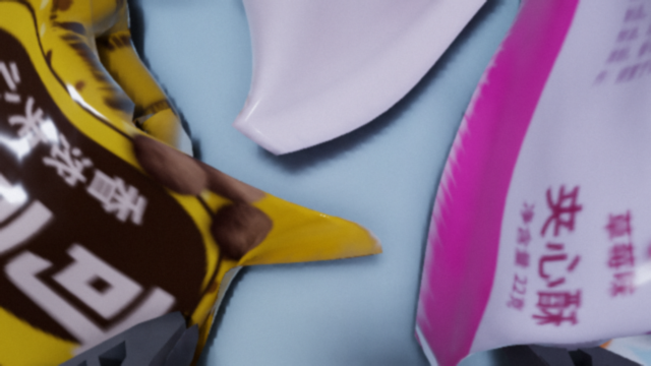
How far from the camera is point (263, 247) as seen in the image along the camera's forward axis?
13.4 centimetres

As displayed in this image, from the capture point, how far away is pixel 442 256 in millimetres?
126

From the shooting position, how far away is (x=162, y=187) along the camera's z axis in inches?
4.74

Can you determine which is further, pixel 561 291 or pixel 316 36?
pixel 316 36

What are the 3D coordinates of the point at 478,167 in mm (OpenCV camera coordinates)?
(33, -3, 126)

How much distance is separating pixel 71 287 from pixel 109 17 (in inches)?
2.47

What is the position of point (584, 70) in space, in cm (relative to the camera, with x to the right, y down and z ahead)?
(5.1, -2.2, 11.5)

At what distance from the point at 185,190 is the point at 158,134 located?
0.053 ft

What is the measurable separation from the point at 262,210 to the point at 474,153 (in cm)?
4.9

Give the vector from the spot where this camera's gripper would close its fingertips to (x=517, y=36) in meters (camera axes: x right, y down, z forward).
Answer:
(0.042, -0.068, 0.008)

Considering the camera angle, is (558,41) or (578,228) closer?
(578,228)

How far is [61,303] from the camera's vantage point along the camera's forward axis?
0.117 m

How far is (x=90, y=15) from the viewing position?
13.0cm

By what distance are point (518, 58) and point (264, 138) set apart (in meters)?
0.061

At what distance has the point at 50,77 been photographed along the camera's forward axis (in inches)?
4.43

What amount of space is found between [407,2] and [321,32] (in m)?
0.020

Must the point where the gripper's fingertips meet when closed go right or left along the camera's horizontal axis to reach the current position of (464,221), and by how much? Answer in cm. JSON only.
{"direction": "right", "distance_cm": 2.6}

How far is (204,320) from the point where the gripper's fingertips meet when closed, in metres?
0.033

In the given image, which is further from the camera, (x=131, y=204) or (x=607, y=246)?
(x=131, y=204)

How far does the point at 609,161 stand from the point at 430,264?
0.146 ft

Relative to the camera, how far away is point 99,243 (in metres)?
0.118

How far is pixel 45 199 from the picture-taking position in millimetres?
112

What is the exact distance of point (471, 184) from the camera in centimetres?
12.6

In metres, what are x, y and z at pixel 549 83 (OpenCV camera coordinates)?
(0.046, -0.020, 0.119)
